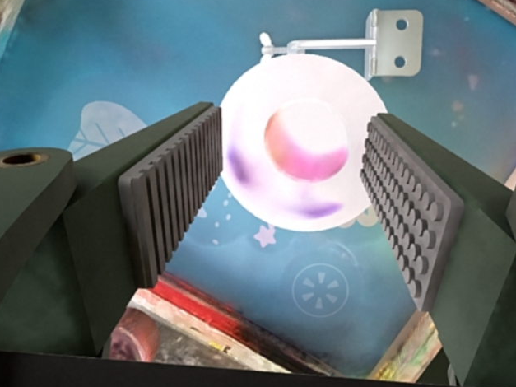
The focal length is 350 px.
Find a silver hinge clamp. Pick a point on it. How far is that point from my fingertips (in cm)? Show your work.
Where the fingertips would meet: pixel (292, 143), depth ≈ 11.9 cm
Silver hinge clamp: pixel (382, 39), depth ≈ 31.4 cm
Forward = object depth − fingertip depth = 31.4 − 11.9 = 19.5 cm
Right of the fingertips ≈ 8.7 cm
Down from the fingertips ≈ -13.0 cm
Total distance = √(forward² + right² + down²) = √(19.5² + 8.7² + (-13.0)²) = 25.0 cm
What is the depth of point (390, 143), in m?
0.088
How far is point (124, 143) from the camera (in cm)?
6.8
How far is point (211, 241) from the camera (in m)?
0.371
